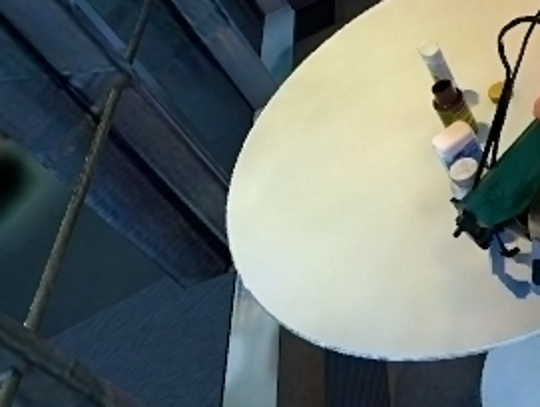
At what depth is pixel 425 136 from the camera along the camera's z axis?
3.508ft

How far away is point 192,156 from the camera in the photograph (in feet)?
7.93

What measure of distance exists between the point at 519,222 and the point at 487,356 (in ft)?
4.38

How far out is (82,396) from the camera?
5.233 feet

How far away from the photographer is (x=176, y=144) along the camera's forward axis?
2.38 metres

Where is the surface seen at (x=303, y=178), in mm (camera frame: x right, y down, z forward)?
(63, -45, 1175)

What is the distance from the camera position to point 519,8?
114.5 cm

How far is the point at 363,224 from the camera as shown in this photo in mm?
1022

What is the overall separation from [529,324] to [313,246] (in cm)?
38.4

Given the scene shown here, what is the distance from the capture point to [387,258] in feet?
3.12

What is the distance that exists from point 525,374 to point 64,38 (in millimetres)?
1683

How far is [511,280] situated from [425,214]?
18.8 centimetres

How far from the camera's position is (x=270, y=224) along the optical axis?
3.761 feet

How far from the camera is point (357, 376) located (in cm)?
213.0

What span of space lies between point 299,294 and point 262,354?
1456mm

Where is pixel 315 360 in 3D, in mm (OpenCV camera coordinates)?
(163, 529, 2267)

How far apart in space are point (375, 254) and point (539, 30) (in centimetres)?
49.8

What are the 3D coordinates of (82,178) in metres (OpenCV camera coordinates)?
(-0.504, -0.072, 1.922)
